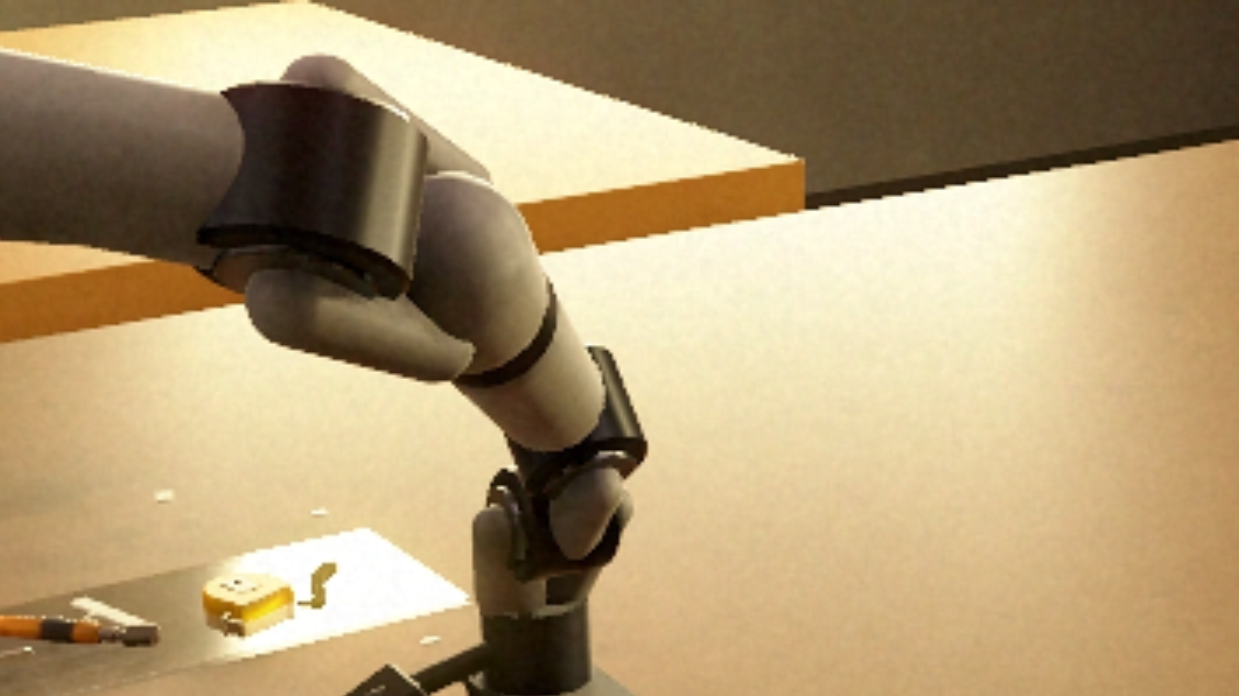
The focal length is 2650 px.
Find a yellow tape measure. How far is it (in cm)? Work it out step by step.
Pixel: (260, 603)
Edges: (203, 606), (294, 606)
Apparent span = 294 − 203 = 91 px
Actual span ≈ 5.9 cm
Distance = focal length × actual span / apparent span = 2650 × 5.9 / 91 = 171.8 cm
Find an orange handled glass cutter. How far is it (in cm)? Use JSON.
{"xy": [19, 627], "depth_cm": 174.4}
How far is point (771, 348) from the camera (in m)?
2.374
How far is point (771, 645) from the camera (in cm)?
174.0
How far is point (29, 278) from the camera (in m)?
2.557
